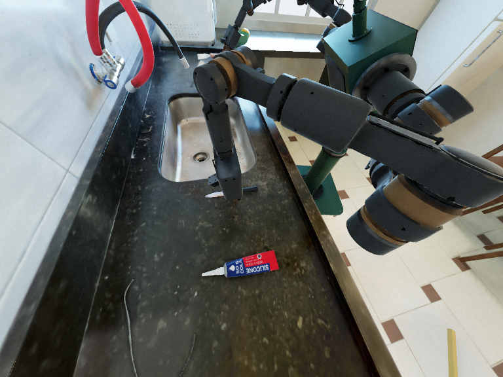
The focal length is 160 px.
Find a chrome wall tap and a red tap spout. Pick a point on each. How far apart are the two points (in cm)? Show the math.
Chrome wall tap: at (109, 63), depth ≈ 41.5 cm
Red tap spout: at (131, 86), depth ≈ 41.1 cm
Offset across the image ≈ 8.8 cm
Depth offset = 41.5 - 41.1 = 0.4 cm
Straight-line distance = sqrt(offset across the image^2 + depth offset^2) = sqrt(8.8^2 + 0.4^2) = 8.8 cm
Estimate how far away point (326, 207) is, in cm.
123.1
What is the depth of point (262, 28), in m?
1.514
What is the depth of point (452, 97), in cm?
32.8
